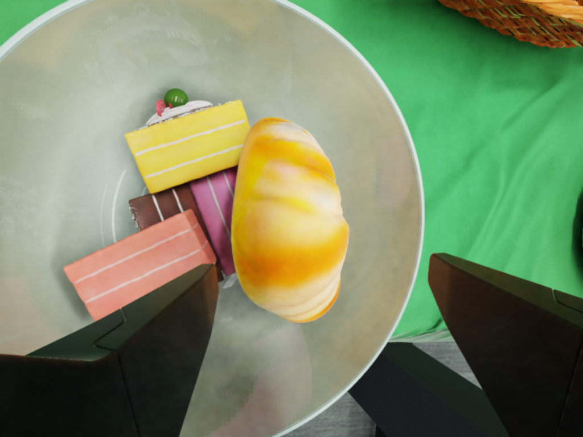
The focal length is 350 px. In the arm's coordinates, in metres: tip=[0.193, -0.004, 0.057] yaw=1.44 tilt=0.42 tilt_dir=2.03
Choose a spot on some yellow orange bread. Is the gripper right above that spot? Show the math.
Yellow orange bread: pixel (303, 277)
Where the gripper would land: (291, 256)
Offset right in the picture: about 0.005 m
Offset up in the picture: about -0.009 m
Picture right, in the arm's axes = (cos(yaw), sin(yaw)) = (cos(1.44), sin(1.44)) = (0.130, 0.991)
Picture up, in the arm's axes = (-sin(yaw), cos(yaw)) = (-0.991, 0.130)
Move = offset right * picture right + offset up * picture up = 0.005 * (0.130, 0.991) + (-0.009) * (-0.991, 0.130) = (0.010, 0.004) m
New position = tip + move = (0.193, -0.004) + (0.010, 0.004) = (0.203, 0.000) m
Distance to move = sqrt(0.010^2 + 0.004^2) = 0.011 m
Lined up (within 0.02 m)? 0.011 < 0.02, so yes
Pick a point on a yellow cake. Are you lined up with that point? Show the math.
Yellow cake: pixel (190, 127)
Where the gripper would land: (291, 256)
Offset right in the picture: about -0.029 m
Offset up in the picture: about 0.061 m
Picture right, in the arm's axes = (cos(yaw), sin(yaw)) = (cos(1.44), sin(1.44)) = (0.130, 0.991)
Picture up, in the arm's axes = (-sin(yaw), cos(yaw)) = (-0.991, 0.130)
Move = offset right * picture right + offset up * picture up = -0.029 * (0.130, 0.991) + 0.061 * (-0.991, 0.130) = (-0.064, -0.021) m
New position = tip + move = (0.193, -0.004) + (-0.064, -0.021) = (0.129, -0.025) m
Distance to move = sqrt((-0.064)^2 + (-0.021)^2) = 0.067 m
Lined up (within 0.02 m)? 0.067 >= 0.02, so no
